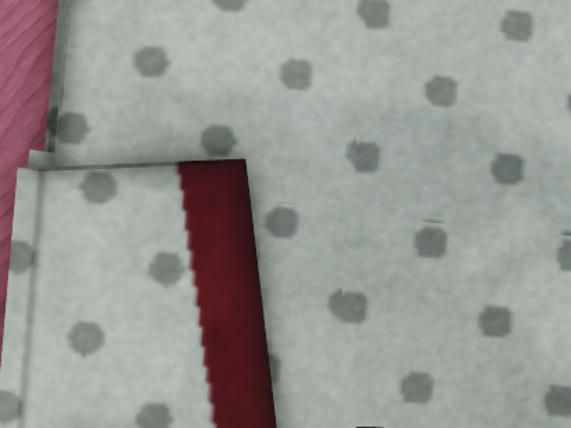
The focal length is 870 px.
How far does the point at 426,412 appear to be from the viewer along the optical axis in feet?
0.717

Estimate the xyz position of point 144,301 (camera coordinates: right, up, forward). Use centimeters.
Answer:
(-3.4, -2.1, 20.7)

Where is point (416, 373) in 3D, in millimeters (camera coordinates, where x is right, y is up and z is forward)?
(32, -39, 218)

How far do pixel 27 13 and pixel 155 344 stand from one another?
90 mm

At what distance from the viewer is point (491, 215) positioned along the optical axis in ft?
0.724

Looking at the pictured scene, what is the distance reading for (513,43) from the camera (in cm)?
22.2

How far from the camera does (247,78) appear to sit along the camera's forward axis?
0.706ft

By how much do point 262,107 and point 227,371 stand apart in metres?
0.065

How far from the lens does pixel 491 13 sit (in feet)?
0.728

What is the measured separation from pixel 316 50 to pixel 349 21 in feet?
0.036

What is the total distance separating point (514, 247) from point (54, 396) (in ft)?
0.388

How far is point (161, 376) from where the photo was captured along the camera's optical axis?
208mm

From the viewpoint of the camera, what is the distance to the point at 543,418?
222mm

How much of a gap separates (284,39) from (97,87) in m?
0.048

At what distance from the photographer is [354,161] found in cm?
21.7

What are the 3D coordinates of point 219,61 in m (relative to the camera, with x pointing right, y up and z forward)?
(-0.016, 0.038, 0.214)

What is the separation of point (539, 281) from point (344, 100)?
0.217 ft

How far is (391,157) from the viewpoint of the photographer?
218 mm
